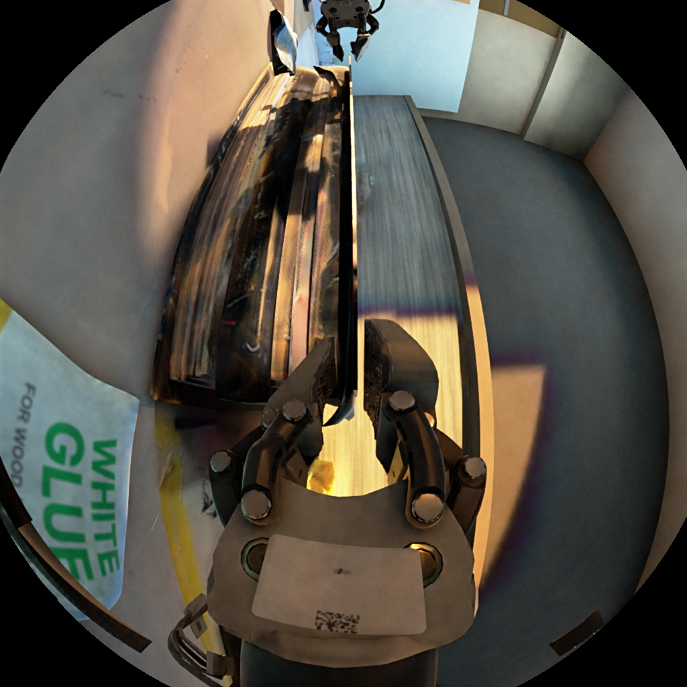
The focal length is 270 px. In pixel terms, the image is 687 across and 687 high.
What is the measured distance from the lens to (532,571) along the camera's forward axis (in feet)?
1.81

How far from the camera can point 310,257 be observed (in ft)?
0.69

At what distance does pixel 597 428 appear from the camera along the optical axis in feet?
2.20

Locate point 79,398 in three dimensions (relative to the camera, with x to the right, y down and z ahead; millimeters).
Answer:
(-130, 27, 82)

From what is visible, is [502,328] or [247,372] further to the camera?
[502,328]

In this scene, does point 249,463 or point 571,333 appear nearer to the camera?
point 249,463

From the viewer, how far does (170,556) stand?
142 millimetres

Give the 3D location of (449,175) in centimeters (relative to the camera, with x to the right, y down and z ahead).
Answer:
(49.7, -79.1, 100.5)

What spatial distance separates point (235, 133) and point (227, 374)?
307 millimetres

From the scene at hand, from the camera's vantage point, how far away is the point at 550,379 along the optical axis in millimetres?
745

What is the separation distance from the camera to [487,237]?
90.4 cm

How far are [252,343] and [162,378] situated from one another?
0.264 ft

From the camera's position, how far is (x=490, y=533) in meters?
0.63

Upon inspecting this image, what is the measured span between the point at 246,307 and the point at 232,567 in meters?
0.17

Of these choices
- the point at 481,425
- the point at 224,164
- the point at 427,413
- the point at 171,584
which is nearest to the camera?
the point at 427,413

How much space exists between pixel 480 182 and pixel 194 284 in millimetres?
1329

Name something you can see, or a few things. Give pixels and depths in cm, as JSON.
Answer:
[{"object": "flat board", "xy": [355, 380], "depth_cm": 14.8}]

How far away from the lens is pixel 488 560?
600mm
